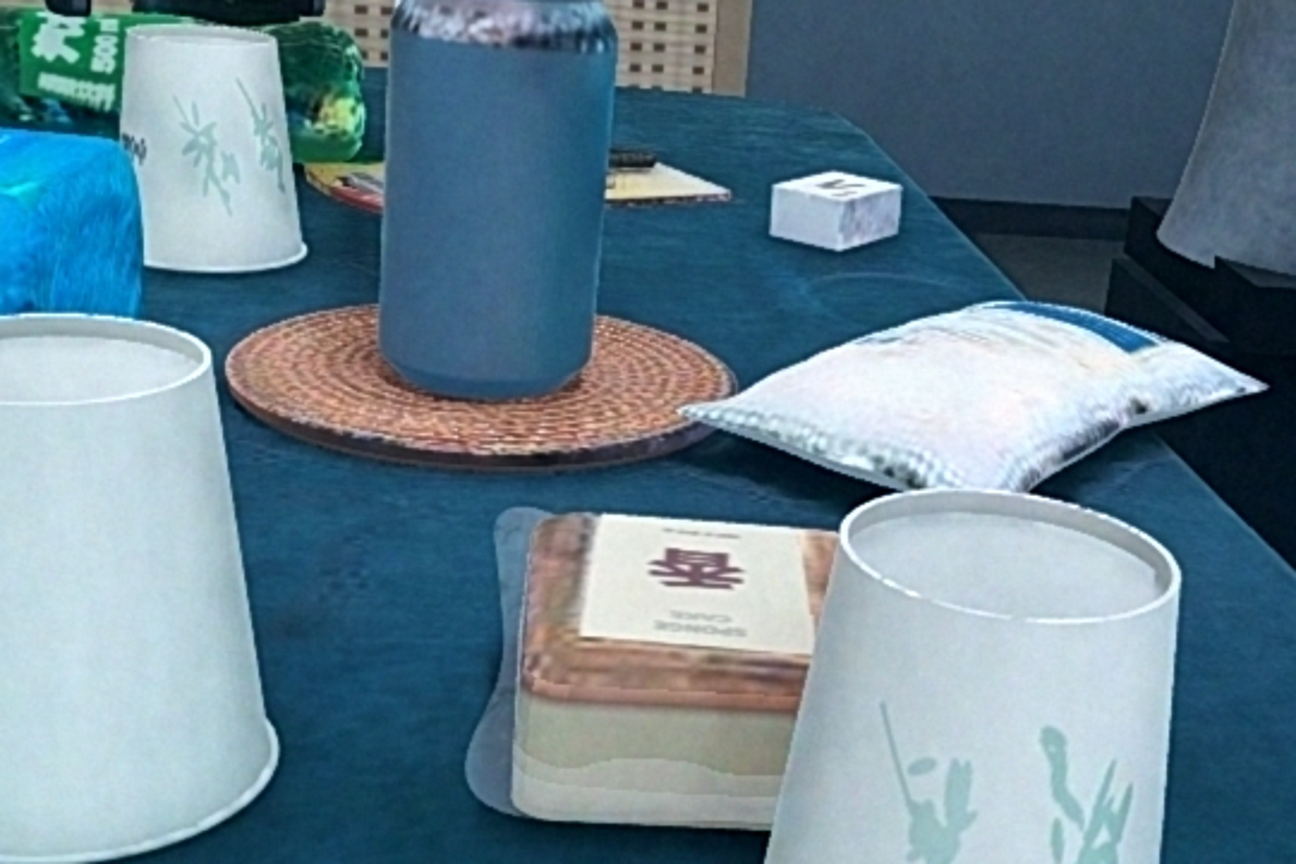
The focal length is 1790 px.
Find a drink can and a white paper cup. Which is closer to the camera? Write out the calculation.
Drink can: at (513, 49), depth ≈ 49.7 cm
White paper cup: at (207, 135), depth ≈ 65.1 cm
Depths: 49.7 < 65.1
Closer to the camera: drink can
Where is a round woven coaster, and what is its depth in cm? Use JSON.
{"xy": [298, 360], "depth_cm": 56.1}
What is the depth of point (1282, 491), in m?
0.771
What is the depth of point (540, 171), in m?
0.514
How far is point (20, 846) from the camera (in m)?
0.309
